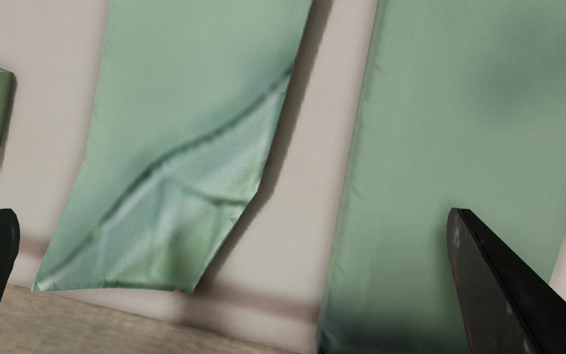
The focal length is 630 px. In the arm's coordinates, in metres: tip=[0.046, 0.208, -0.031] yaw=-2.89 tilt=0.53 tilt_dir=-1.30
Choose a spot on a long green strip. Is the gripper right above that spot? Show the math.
Long green strip: pixel (194, 130)
Going straight down, the gripper lands at: (255, 178)
Error right in the image ≈ -0.015 m
Error up in the image ≈ 0.012 m
Image right, in the arm's axes = (cos(yaw), sin(yaw)) = (cos(-2.89), sin(-2.89)) = (-0.969, -0.249)
Image up, in the arm's axes = (-sin(yaw), cos(yaw)) = (0.249, -0.969)
Move = error right × image right + error up × image up = -0.015 × (-0.969, -0.249) + 0.012 × (0.249, -0.969) = (0.018, -0.008) m
Goal = tip + move = (0.046, 0.208) + (0.018, -0.008) = (0.064, 0.200) m
Distance to move = √(0.018² + (-0.008)²) = 0.01970 m
Lined up (within 0.02 m)? 0.01970 < 0.02, so yes
